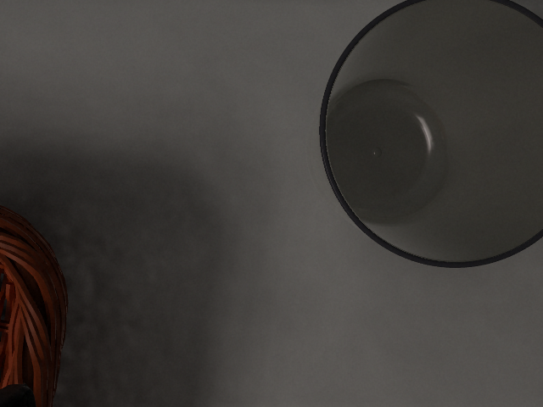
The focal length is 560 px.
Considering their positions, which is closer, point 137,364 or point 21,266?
point 21,266

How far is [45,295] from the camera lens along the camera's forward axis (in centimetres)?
16.8

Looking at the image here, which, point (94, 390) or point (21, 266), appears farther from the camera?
point (94, 390)

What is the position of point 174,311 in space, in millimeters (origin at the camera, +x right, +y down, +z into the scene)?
(-41, 46, 236)

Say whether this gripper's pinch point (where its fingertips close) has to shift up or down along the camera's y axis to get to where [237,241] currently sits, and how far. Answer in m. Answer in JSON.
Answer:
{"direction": "up", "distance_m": 0.026}

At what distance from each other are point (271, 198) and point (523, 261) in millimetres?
111

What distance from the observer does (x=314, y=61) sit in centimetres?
23.3

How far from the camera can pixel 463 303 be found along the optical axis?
9.38 inches

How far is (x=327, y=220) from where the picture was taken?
23.6 cm

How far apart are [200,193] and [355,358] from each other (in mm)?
96

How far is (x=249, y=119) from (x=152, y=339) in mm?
102

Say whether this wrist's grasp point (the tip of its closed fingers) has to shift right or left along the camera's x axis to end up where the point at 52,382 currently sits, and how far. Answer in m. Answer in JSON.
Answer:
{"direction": "left", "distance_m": 0.073}

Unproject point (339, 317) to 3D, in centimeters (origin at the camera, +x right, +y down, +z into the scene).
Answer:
(2.9, 4.9, 23.7)

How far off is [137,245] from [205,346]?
5.2 cm

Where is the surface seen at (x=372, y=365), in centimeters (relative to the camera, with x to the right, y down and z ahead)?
(4.3, 6.9, 23.8)

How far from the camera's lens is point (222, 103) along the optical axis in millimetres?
233

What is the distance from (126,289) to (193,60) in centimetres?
10.0

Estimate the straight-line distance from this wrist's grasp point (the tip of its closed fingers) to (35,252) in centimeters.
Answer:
10.0

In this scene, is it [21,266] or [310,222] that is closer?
[21,266]

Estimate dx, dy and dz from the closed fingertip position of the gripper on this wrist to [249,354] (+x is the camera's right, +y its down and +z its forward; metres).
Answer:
(-0.014, 0.022, 0.125)

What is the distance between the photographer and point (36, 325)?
0.545ft

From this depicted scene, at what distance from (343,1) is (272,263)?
114mm

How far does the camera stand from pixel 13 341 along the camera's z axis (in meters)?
0.22

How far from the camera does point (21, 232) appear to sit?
172mm

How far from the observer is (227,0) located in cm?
23.2
